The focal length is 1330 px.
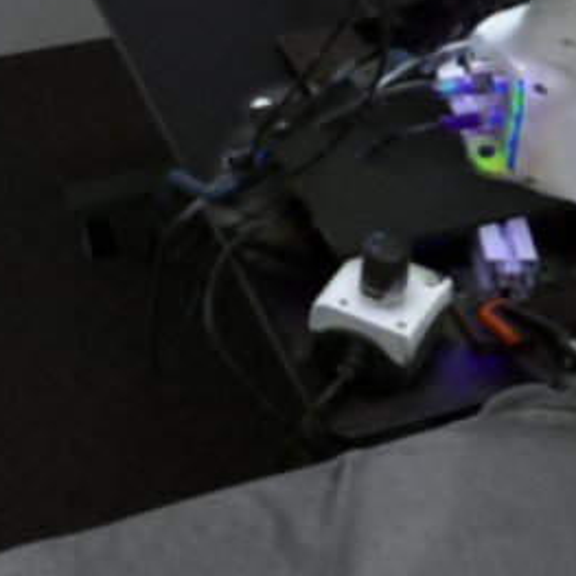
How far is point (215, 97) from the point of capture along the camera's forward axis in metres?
1.27

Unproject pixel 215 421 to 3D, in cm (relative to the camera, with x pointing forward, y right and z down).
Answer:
(193.8, -10.6, 19.6)

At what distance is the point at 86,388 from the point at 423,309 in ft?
3.56

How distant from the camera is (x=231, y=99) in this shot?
127.3 cm

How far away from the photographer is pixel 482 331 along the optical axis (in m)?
1.02

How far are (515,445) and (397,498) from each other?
102 mm

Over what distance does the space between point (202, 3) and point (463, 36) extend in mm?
313

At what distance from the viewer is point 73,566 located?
2.833ft

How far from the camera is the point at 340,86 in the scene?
1.27m

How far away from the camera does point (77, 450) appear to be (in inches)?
74.41

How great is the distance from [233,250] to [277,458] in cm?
82.4

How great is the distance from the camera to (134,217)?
228.6 cm

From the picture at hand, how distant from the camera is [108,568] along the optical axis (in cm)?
86.3

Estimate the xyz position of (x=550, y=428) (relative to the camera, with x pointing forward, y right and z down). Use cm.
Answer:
(96.7, 19.2, 10.2)
